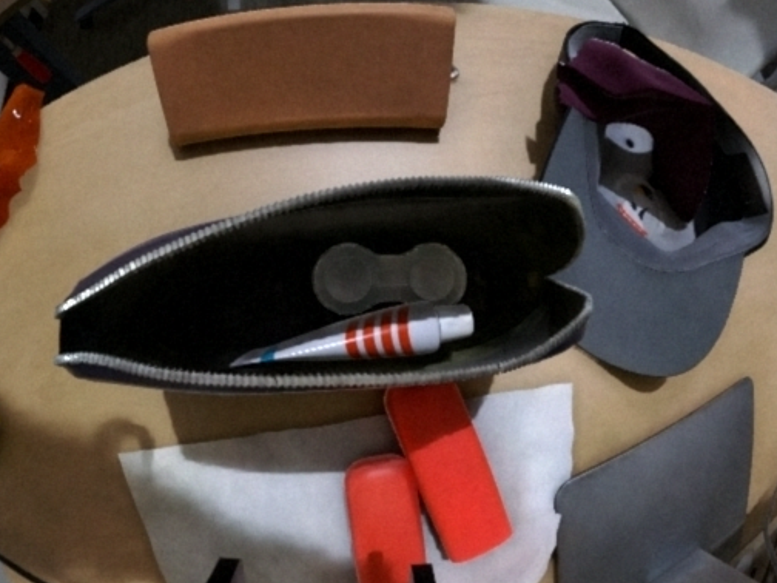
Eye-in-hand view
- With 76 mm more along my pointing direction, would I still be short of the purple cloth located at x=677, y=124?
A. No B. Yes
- A.
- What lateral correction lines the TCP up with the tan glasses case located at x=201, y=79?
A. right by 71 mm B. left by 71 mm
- B.
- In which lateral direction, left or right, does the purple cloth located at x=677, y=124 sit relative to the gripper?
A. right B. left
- A.
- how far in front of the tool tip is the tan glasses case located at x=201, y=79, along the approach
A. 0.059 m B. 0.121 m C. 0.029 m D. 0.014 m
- A.
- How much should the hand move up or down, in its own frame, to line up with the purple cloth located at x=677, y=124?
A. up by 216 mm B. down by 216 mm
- A.
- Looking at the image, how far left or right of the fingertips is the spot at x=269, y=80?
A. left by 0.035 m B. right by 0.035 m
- A.
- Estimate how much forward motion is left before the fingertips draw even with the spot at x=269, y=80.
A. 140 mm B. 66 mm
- B.
